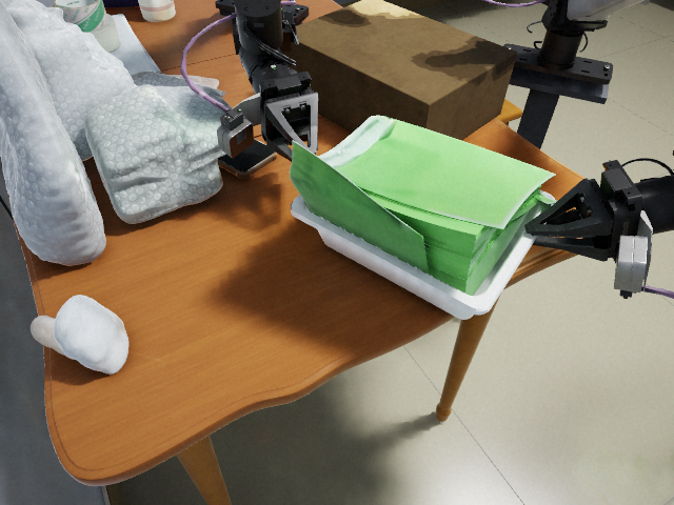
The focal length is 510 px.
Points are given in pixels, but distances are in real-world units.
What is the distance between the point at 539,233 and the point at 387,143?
208 millimetres

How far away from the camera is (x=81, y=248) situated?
0.625 meters

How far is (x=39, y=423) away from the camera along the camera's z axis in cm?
82.9

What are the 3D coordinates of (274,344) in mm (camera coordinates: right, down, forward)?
(-70, 103, 573)

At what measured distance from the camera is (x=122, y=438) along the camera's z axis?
49.8cm

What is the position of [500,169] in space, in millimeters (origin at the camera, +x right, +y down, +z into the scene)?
(182, -92, 571)

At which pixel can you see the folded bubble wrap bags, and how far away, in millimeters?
(146, 175), 663 millimeters

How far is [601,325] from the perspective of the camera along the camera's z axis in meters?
1.509

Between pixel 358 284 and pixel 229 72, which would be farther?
pixel 229 72

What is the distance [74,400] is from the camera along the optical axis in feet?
1.721

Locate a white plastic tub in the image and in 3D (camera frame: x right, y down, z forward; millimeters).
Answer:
(486, 293), at (151, 41, 522)

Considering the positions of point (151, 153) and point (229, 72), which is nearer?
point (151, 153)

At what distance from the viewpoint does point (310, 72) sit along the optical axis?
2.794 ft

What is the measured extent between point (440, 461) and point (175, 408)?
35.12 inches

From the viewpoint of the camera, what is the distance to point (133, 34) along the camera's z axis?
1.087 metres

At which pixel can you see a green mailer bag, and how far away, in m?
[364,154], 0.620 m

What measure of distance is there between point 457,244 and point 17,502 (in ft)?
1.989

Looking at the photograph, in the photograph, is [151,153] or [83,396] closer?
[83,396]

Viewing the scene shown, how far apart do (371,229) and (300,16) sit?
0.729m

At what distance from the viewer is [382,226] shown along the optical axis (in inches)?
20.67
